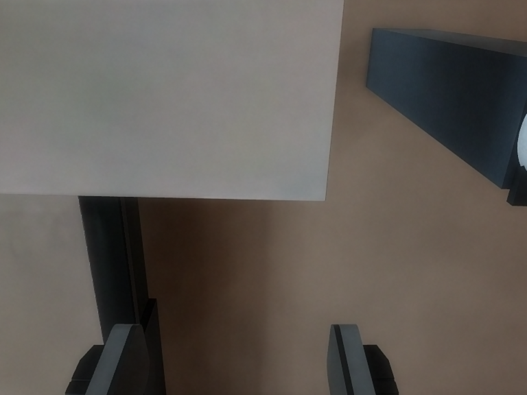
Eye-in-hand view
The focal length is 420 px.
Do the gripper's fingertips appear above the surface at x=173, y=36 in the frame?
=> No.
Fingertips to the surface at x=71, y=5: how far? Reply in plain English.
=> Straight-line range from the fingertips to the surface at x=71, y=5: 0.310m.
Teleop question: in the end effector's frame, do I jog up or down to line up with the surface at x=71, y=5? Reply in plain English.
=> For pointing at the surface at x=71, y=5, the required vertical shift in the gripper frame is up.
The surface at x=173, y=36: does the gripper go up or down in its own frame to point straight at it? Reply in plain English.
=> In the gripper's frame, pointing straight at the surface at x=173, y=36 requires the gripper to move up.
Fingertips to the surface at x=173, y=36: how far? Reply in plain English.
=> Straight-line range from the fingertips to the surface at x=173, y=36: 0.279m.
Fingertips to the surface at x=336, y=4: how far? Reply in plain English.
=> Straight-line range from the fingertips to the surface at x=336, y=4: 0.287m.
